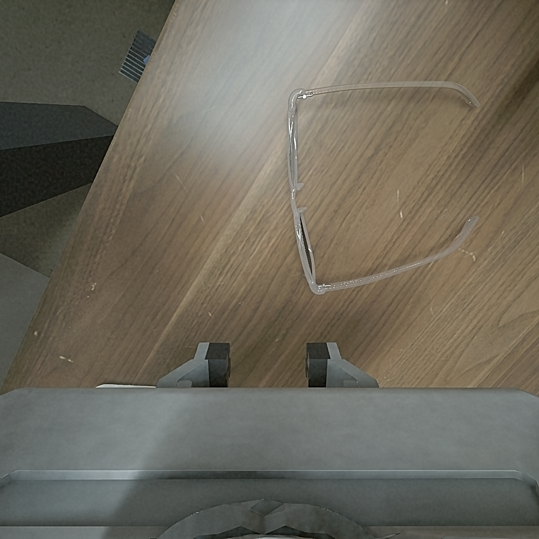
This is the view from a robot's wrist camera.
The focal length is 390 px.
L/R offset from the gripper to point (112, 316): Left: 14.2 cm
L/R offset from the gripper to the glasses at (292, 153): Right: 1.6 cm
L/R offset from the gripper to point (73, 283): Left: 17.2 cm
